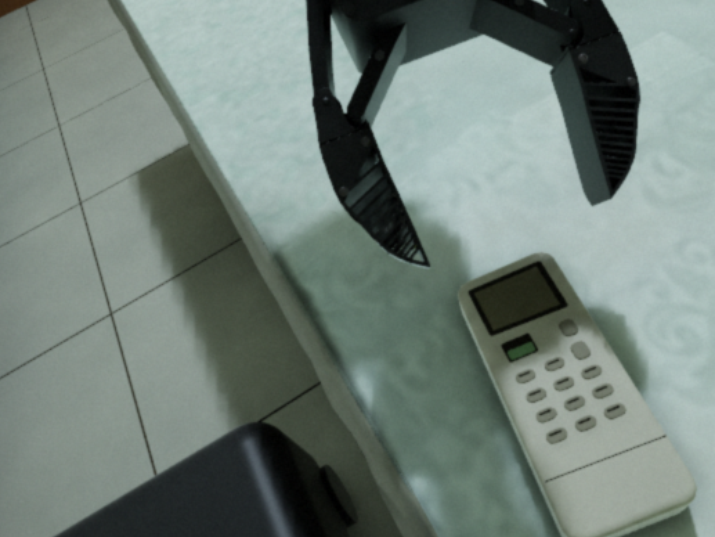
Checking: how far is the white air conditioner remote at (x=531, y=321) from my camera right now?

Around 247 mm.

what depth is the spot at (x=614, y=150) at

About 205 mm from the camera.

Which one is more in the foreground, the spot at (x=617, y=471) or the spot at (x=530, y=382)?

The spot at (x=617, y=471).

Along the viewing direction, how far away is the spot at (x=372, y=38)?

It's about 219 mm away.

How distant is the white air conditioner remote at (x=531, y=321) from the spot at (x=564, y=367)?

Approximately 29 mm.

How far away does the spot at (x=613, y=123) sit from the point where this was shot?

Estimated at 210 mm.

What's the camera's distance to the spot at (x=564, y=367)?

About 227 mm from the camera.

Length of the straight line joining the spot at (x=617, y=471) and the spot at (x=372, y=38)?

They're about 201 mm apart.

